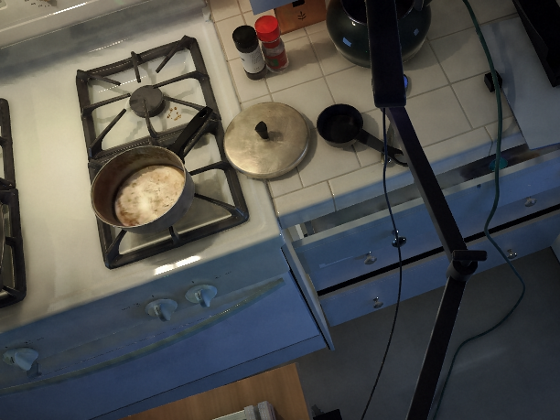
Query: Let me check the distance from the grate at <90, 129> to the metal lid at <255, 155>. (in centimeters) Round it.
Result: 36 cm.
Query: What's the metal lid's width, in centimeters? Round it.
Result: 16 cm.
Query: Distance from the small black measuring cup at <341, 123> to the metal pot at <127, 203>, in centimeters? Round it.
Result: 41 cm.
